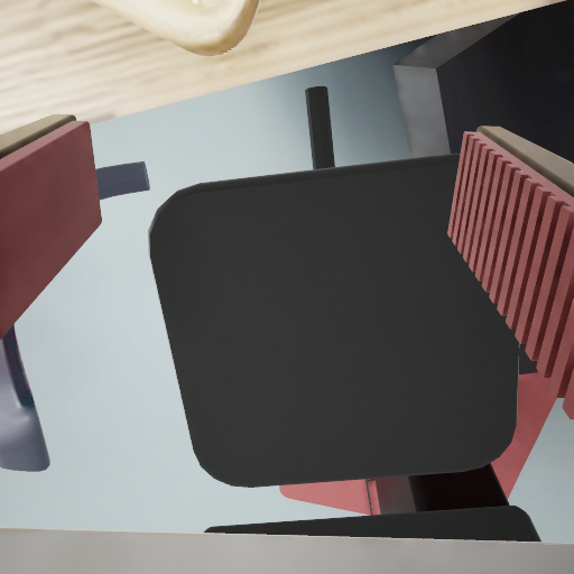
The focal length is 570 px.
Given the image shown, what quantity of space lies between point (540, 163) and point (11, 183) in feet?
0.253

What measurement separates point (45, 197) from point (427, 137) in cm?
72.8

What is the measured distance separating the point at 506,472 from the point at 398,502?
0.376 meters

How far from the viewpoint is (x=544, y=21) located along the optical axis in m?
0.587

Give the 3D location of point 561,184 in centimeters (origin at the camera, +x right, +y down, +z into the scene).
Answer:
(3.7, -1.4, 7.7)

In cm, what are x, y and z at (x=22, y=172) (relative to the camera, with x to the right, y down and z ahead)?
(-3.9, -1.7, 8.3)

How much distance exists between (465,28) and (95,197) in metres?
0.754

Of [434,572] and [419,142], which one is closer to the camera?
[434,572]

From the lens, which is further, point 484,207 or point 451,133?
point 451,133

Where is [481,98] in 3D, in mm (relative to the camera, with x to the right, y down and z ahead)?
(211, -205, 616)

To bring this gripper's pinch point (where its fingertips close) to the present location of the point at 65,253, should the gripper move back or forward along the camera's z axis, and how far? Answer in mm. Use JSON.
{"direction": "back", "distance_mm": 22}

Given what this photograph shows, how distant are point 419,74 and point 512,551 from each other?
0.749 meters

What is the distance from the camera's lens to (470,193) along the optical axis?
0.345 ft

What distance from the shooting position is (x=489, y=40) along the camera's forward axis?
0.595 metres

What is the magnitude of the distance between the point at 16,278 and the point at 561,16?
657 millimetres

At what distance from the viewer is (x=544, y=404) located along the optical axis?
1097 mm

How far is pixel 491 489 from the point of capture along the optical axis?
2.889 ft

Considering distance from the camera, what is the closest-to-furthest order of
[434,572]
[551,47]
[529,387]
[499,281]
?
[434,572], [499,281], [551,47], [529,387]

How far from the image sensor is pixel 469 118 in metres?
0.625

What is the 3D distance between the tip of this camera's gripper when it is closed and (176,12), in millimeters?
90

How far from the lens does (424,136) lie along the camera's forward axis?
0.781 metres

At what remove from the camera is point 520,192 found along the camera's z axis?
8.3 cm

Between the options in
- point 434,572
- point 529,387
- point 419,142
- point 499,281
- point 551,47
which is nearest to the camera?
point 434,572

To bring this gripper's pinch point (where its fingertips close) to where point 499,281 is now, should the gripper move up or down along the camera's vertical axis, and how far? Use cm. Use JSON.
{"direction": "down", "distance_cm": 2.4}

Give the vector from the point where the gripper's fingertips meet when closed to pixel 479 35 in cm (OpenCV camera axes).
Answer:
(21.3, -25.0, 50.0)

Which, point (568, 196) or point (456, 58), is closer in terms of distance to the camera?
point (568, 196)

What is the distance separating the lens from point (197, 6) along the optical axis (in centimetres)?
19.3
